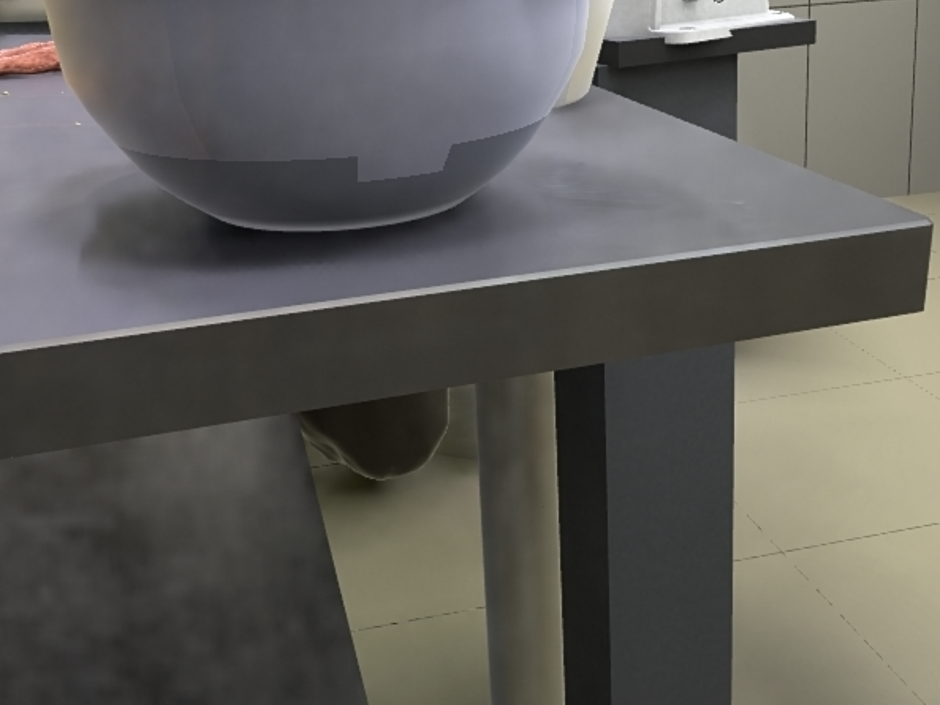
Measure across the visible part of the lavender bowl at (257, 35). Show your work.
Real size ≈ 21.0 cm
Edges: (69, 86), (577, 62)
Size in pixels = √((577 - 69)² + (86 - 62)²) = 509 px
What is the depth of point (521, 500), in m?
0.624
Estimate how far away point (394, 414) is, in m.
2.014
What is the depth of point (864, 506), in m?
2.003
